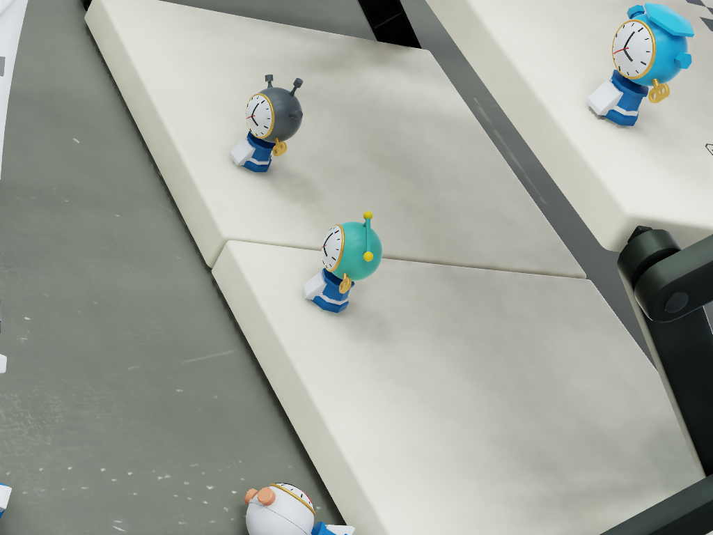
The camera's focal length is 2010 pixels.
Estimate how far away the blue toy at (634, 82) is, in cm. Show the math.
True size: about 5.1 cm
Edges: (613, 121), (673, 10)
Apparent size = sqrt((673 - 613)^2 + (121 - 10)^2) = 126 px
Depth = focal length * true size / apparent size = 2010 * 5.1 / 126 = 81.4 cm
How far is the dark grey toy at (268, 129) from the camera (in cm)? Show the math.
True size: about 4.8 cm
Edges: (253, 171), (283, 88)
Apparent size = sqrt((283 - 253)^2 + (171 - 88)^2) = 88 px
Depth = focal length * true size / apparent size = 2010 * 4.8 / 88 = 109.6 cm
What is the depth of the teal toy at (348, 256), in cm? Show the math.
True size: about 5.1 cm
Edges: (317, 305), (370, 223)
Apparent size = sqrt((370 - 317)^2 + (305 - 223)^2) = 98 px
Depth = focal length * true size / apparent size = 2010 * 5.1 / 98 = 104.6 cm
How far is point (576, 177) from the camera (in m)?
0.794
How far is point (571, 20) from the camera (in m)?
0.899
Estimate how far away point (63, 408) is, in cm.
90.1
